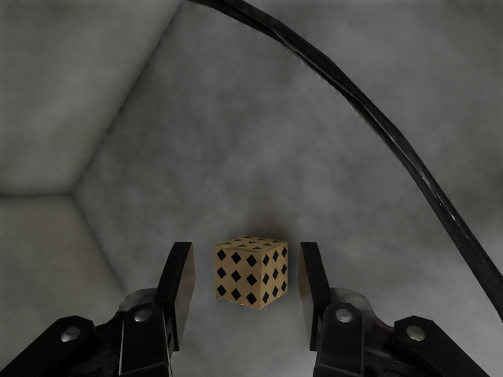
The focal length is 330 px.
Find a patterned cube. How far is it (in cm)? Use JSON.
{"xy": [251, 281], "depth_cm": 16.1}
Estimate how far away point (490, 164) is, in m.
0.13
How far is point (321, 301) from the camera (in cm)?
10.6
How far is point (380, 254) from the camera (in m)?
0.16
